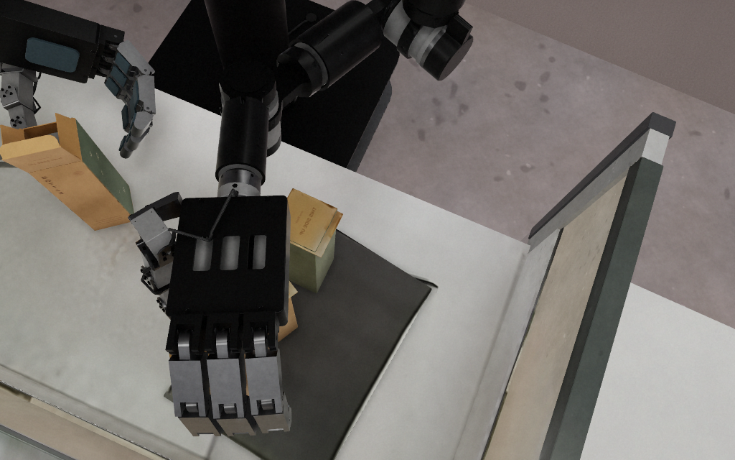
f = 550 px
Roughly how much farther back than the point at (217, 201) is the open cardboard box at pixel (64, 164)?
6.0 in
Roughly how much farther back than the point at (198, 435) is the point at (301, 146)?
31.5 in
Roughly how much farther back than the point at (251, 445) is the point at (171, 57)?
24.0 in
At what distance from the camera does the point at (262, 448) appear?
30.5 in
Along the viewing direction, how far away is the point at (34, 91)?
31.3 in
